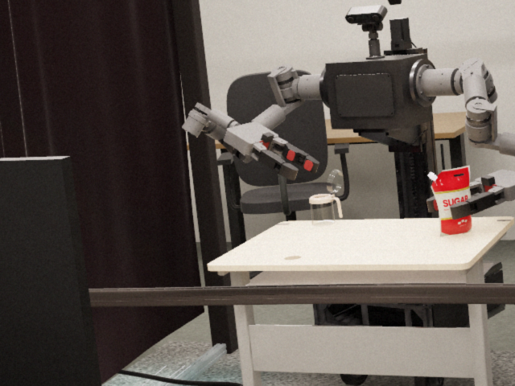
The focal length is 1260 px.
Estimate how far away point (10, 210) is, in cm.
203.0
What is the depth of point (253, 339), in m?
3.91
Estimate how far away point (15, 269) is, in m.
2.05
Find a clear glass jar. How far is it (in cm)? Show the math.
Location: (318, 204)
Opposite edges: (310, 197), (338, 198)
Span in pixels = √((338 − 310)² + (198 − 197)²) = 28 px
Physical span ≈ 9.3 cm
Depth = focal length × physical span ÷ span in pixels = 1260 × 9.3 ÷ 28 = 418.5 cm
